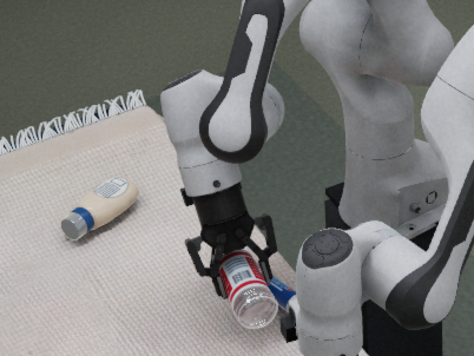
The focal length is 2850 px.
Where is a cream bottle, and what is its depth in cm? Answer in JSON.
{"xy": [109, 206], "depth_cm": 462.1}
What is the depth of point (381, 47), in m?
4.38
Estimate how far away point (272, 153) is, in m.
5.97
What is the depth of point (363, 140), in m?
4.51
